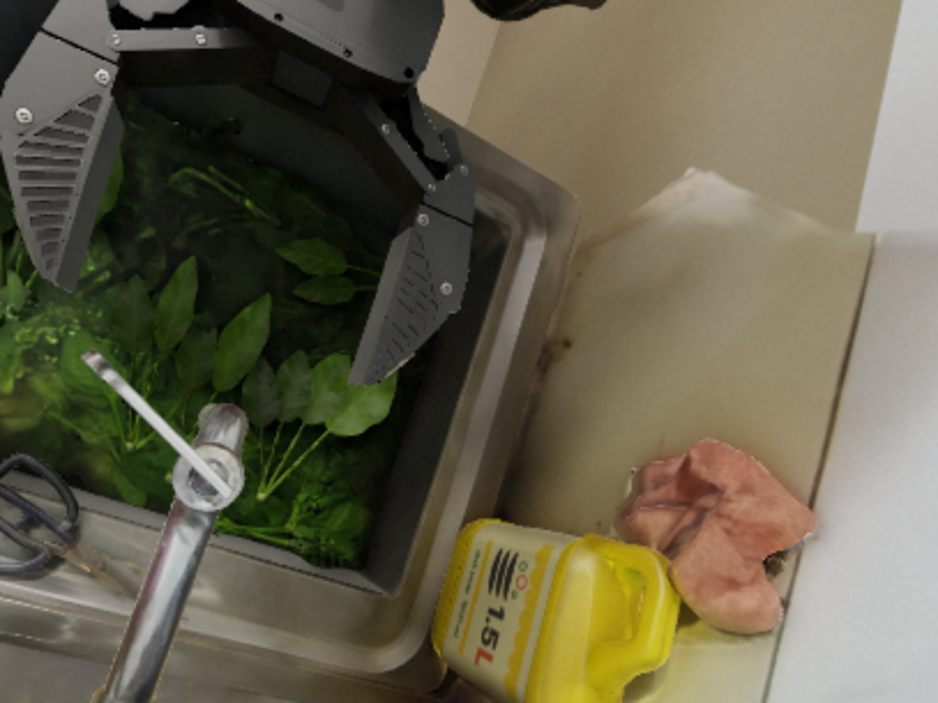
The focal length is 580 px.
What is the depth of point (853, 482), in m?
0.33
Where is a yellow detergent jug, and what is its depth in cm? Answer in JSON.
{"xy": [505, 628], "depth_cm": 45.1}
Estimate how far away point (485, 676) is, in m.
0.46
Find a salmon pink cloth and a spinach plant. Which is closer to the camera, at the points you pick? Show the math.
Salmon pink cloth: pixel (717, 519), depth: about 34.9 cm
Spinach plant: pixel (203, 367), depth: about 61.5 cm
Depths: 34.9 < 61.5
Answer: salmon pink cloth
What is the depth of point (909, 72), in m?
0.39
